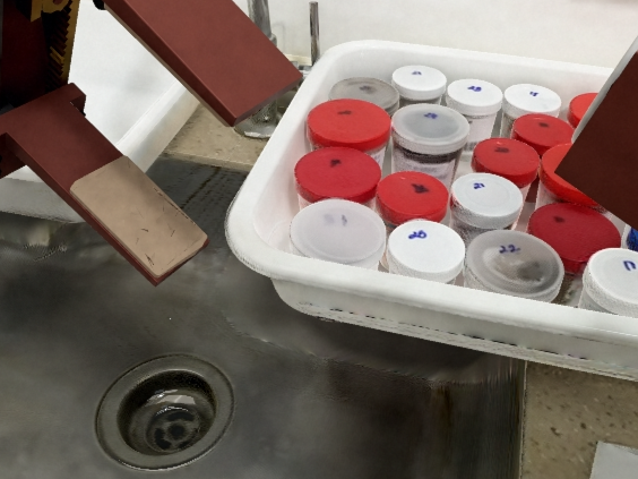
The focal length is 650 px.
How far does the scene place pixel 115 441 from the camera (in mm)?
457

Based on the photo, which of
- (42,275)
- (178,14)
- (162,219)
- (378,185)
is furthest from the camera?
(42,275)

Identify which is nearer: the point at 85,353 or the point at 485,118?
the point at 485,118

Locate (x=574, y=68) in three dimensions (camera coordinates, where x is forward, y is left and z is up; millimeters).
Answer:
(484, -196, 131)

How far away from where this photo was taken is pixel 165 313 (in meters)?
0.54

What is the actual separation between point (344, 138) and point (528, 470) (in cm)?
22.2

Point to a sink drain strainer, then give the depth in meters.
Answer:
[182, 426], 0.493 meters

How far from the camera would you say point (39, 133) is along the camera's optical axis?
8.34 inches

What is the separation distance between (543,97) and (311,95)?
6.80 inches

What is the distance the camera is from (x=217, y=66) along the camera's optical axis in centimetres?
14.1

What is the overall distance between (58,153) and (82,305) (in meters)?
0.36

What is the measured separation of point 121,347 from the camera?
51.4 centimetres

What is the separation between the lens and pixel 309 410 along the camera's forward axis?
1.536 ft

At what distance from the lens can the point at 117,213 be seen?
207 mm

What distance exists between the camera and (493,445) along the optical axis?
14.70 inches

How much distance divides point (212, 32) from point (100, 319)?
0.43 metres

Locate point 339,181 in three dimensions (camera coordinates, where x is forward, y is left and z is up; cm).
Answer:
(38.8, -1.3, 3.5)

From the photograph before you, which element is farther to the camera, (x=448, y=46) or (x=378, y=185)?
(x=448, y=46)
